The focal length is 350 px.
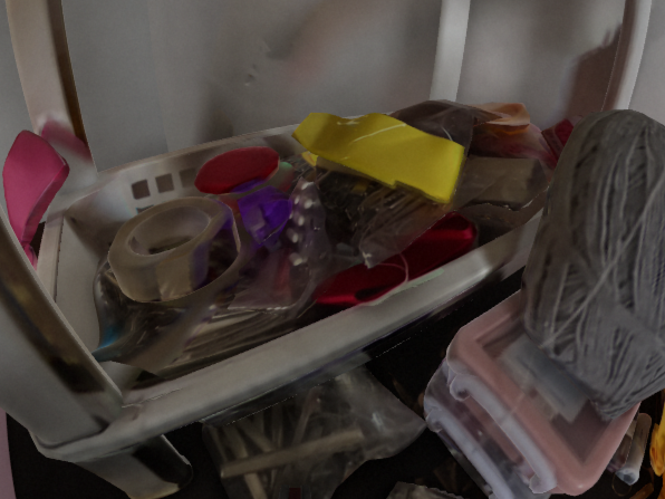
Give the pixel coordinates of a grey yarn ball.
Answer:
(607, 246)

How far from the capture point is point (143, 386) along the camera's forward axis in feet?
0.297

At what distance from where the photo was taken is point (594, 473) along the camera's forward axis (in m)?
0.083

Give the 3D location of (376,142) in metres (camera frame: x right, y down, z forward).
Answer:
(0.024, -0.058, 0.181)

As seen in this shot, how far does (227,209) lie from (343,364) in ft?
0.300

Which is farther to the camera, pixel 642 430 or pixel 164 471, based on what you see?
pixel 642 430

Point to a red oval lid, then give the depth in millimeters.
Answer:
(262, 161), 204 millimeters

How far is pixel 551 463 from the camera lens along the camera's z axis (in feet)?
0.293

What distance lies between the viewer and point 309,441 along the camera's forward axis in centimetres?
15.1

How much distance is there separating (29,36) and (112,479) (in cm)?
22.8

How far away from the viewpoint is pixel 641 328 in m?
0.079

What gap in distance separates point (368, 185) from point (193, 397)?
13.3 cm

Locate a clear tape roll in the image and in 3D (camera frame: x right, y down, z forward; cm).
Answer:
(185, 262), at (-5.8, 0.5, 12.7)

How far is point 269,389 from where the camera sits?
0.335ft

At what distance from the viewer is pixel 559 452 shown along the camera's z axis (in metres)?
0.090

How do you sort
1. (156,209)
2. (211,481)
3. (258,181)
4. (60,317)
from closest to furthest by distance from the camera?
(60,317) → (211,481) → (156,209) → (258,181)

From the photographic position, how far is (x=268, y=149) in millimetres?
218

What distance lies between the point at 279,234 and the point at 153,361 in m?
0.098

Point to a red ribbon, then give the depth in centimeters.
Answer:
(368,282), 13.8 centimeters

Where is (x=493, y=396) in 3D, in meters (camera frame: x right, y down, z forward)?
(0.062, 0.054, 0.112)

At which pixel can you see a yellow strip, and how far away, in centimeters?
(386, 154), 17.9 centimeters

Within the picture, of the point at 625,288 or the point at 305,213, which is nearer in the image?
the point at 625,288
